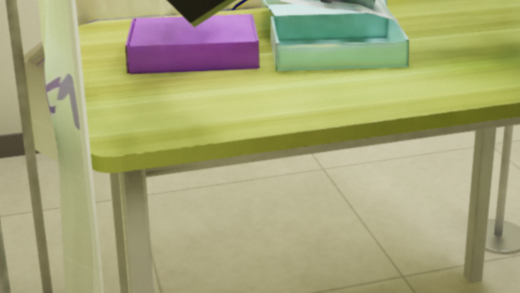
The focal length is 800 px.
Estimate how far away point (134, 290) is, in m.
1.19
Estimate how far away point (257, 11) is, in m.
1.68
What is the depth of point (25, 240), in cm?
221.1
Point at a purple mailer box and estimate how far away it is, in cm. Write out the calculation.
Pixel: (211, 42)
Endpoints: (125, 46), (258, 41)
Span in pixels = sqrt((258 - 125)^2 + (46 - 41)^2) = 133 px
Actual span ≈ 22.2 cm
Distance = focal length * actual span / span in pixels = 800 * 22.2 / 133 = 133.5 cm
